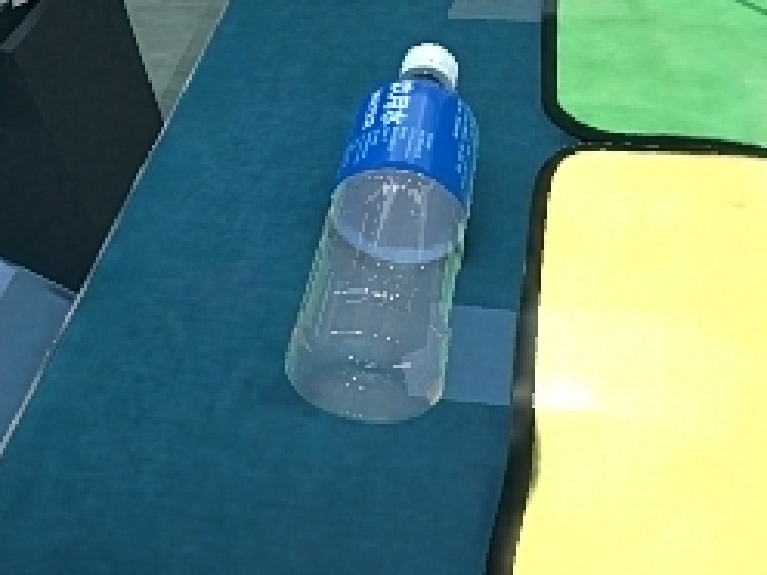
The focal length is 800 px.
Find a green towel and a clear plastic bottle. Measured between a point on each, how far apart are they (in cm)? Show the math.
Green towel: at (663, 44), depth ≈ 50.3 cm
Clear plastic bottle: at (419, 196), depth ≈ 33.6 cm
Offset across the image ≈ 18.1 cm
Depth offset = 50.3 - 33.6 = 16.7 cm
Total distance = sqrt(offset across the image^2 + depth offset^2) = sqrt(18.1^2 + 16.7^2) = 24.6 cm
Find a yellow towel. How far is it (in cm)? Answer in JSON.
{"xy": [700, 421], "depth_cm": 32.7}
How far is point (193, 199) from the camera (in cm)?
41.9
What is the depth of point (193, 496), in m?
0.312
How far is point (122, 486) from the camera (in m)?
0.314
